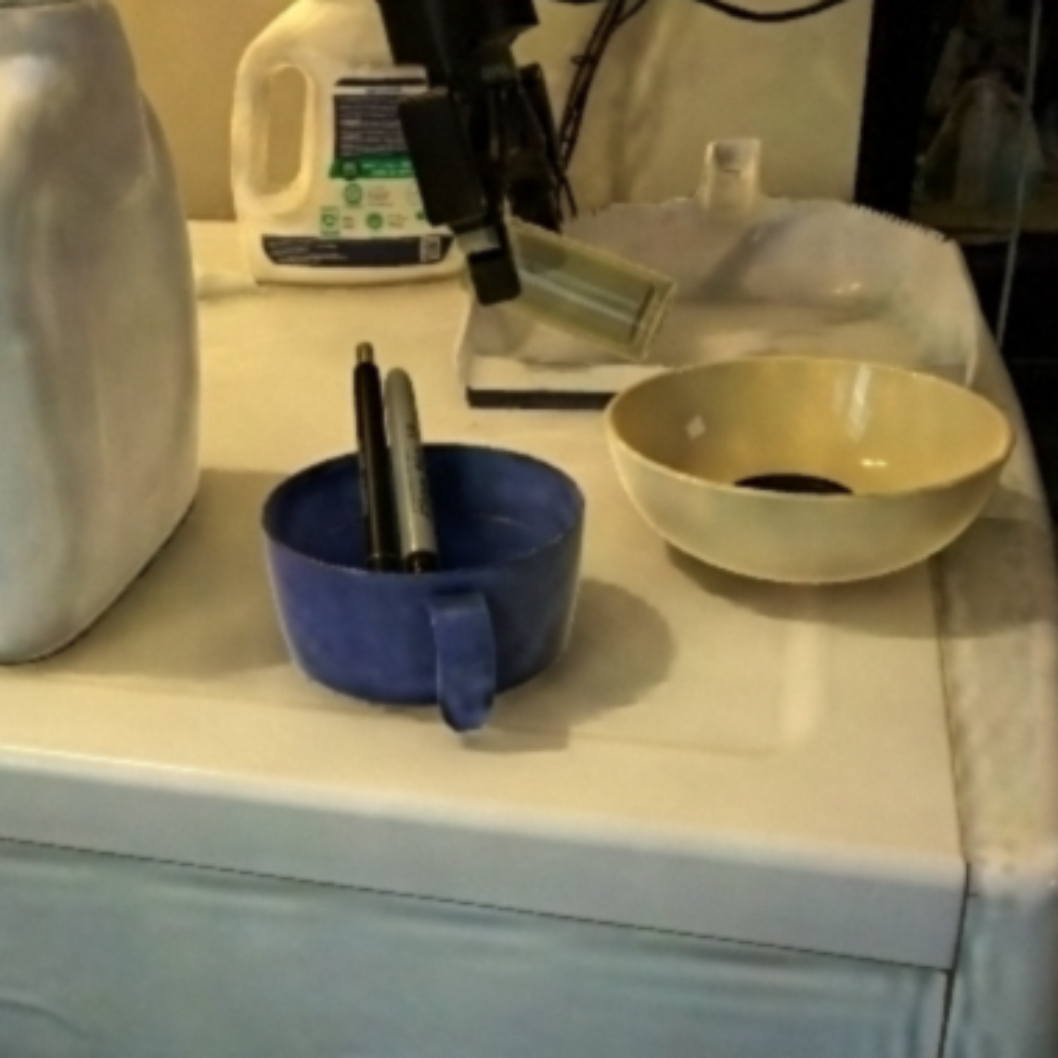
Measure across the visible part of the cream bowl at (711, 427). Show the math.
Actual span: about 12.7 cm
Edges: (616, 469), (1001, 469)
Span in pixels = 1001 - 616 = 385 px
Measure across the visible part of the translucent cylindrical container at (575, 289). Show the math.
Actual span: about 4.4 cm
Edges: (559, 330), (592, 248)
Span in pixels = sqrt((592 - 559)^2 + (330 - 248)^2) = 88 px
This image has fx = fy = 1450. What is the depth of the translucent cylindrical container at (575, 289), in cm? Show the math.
Depth = focal length * actual span / span in pixels = 1450 * 4.4 / 88 = 72.5 cm
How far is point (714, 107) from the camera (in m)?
1.060
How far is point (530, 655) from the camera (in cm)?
45.7
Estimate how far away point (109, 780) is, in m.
0.434
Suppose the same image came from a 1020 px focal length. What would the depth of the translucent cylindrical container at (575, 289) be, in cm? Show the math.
Depth = focal length * actual span / span in pixels = 1020 * 4.4 / 88 = 51.0 cm
